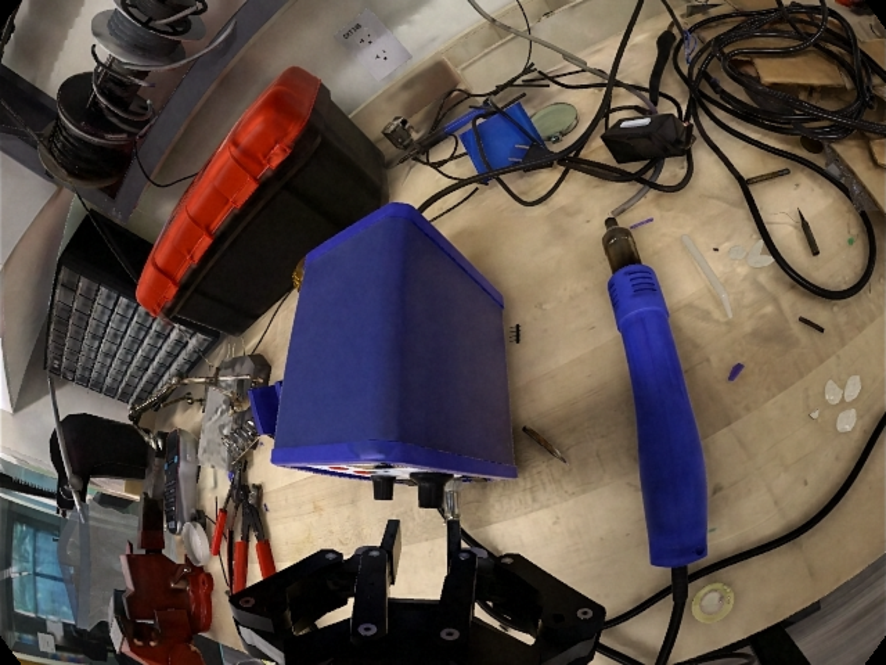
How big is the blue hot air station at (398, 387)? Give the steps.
Real span ≈ 16.1 cm
Opposite edges: (366, 480), (450, 242)
Span in the image = √((450 − 366)² + (480 − 242)²) = 252 px
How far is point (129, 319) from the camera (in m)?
0.569
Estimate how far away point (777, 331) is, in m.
0.173
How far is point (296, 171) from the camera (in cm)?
38.0
